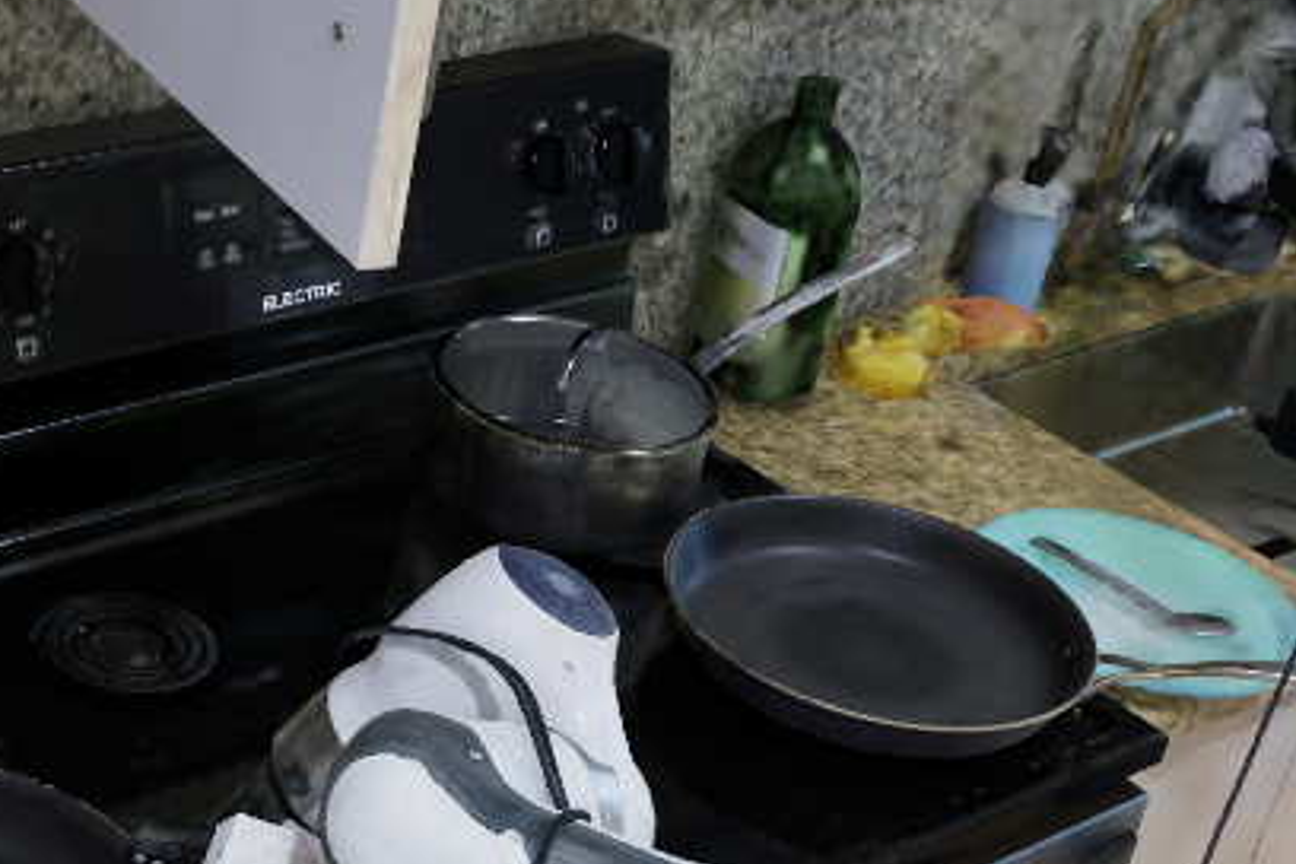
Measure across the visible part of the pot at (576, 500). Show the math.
Real size ≈ 20.8 cm
Edges: (422, 431), (691, 504)
Apparent size = √((691 - 422)² + (504 - 431)²) = 279 px
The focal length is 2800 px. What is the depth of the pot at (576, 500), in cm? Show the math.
Depth = focal length · real size / apparent size = 2800 · 20.8 / 279 = 208.7 cm
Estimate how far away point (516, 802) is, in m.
1.238
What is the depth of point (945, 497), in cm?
237.0
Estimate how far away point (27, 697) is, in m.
1.839
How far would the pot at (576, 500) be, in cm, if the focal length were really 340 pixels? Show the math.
Depth = focal length · real size / apparent size = 340 · 20.8 / 279 = 25.3 cm
